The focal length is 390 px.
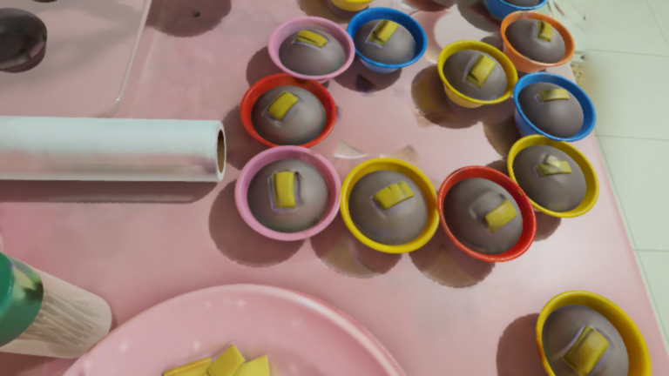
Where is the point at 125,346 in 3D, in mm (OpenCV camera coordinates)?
(-127, 97, 240)

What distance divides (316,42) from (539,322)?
0.922 ft

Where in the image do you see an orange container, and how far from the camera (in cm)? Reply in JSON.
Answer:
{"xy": [534, 37], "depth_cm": 38.3}

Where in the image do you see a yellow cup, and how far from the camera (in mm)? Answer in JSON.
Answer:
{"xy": [557, 171], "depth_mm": 311}

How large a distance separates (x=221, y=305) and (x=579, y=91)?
36.0 centimetres

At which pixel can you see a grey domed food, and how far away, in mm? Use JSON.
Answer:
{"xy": [380, 215], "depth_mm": 284}

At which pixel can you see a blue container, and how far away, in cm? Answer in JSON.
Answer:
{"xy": [561, 100], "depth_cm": 34.8}

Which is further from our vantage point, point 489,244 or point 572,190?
point 572,190

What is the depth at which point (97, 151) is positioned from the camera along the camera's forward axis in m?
0.273

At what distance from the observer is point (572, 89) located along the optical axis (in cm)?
36.9

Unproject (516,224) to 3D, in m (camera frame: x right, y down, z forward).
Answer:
(0.136, 0.027, 0.295)

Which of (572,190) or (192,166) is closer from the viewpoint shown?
(192,166)

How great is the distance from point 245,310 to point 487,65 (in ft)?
0.947

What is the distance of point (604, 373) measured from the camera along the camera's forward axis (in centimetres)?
25.4

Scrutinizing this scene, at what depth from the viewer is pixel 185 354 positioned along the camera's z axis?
0.248m

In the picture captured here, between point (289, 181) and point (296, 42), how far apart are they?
144mm

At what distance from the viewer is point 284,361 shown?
0.835 feet

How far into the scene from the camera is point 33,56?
0.328 m

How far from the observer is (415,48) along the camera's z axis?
1.247 ft

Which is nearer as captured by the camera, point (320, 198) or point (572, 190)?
point (320, 198)

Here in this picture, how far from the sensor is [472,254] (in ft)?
0.925

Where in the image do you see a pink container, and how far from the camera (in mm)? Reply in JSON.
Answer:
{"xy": [333, 185], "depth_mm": 299}

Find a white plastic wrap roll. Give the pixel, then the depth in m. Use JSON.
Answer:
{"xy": [137, 148], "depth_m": 0.276}
